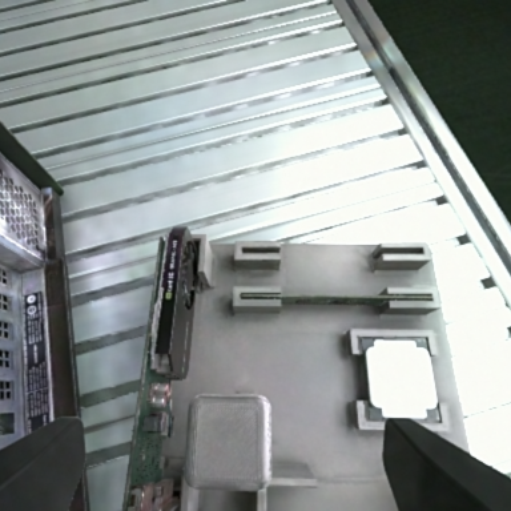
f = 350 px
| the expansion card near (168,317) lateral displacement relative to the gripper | left: 4cm |
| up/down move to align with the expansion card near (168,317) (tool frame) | down: 2cm |
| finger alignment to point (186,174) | left: 5cm and up: 6cm |
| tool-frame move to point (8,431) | left: 16cm, down: 11cm and forward: 15cm |
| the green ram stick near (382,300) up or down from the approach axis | down |
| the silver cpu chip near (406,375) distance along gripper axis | 16cm |
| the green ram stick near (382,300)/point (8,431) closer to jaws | the green ram stick near (382,300) |
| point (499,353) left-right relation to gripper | right |
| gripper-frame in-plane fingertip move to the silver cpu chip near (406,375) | right: 11cm and down: 7cm |
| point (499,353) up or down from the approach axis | down |
